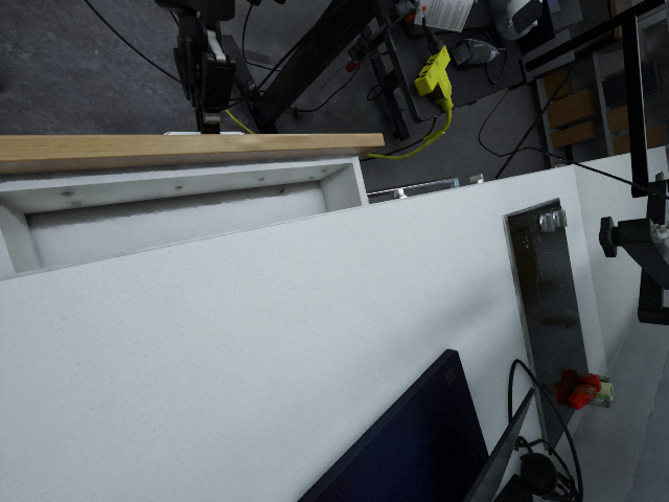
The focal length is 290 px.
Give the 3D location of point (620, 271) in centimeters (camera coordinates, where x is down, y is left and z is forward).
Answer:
(7.2, -100.9, 102.8)

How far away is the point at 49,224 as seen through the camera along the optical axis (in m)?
0.31

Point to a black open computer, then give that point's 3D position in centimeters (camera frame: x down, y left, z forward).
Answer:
(411, 433), at (21.5, -9.1, 34.3)

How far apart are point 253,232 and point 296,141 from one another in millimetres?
138

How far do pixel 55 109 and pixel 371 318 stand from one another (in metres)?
1.12

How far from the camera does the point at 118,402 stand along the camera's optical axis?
203 mm

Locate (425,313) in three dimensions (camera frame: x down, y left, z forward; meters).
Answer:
(0.086, -0.126, 0.400)

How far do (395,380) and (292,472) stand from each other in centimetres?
15.1

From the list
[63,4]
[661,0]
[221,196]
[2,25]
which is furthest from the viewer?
[63,4]

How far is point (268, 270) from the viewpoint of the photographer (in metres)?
0.27

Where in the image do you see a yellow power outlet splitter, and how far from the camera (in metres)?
[439, 91], 0.583 metres

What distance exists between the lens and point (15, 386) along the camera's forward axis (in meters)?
0.17

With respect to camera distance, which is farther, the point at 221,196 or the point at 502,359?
the point at 502,359

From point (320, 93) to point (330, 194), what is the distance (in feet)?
3.75

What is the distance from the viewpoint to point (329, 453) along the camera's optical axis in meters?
0.30

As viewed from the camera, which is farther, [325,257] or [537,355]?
[537,355]

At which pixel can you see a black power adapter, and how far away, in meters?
(535, 464), 0.491 meters

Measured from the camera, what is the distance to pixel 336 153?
404mm

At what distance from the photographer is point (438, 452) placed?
14.52 inches

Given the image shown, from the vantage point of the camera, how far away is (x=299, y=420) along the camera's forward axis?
280 mm
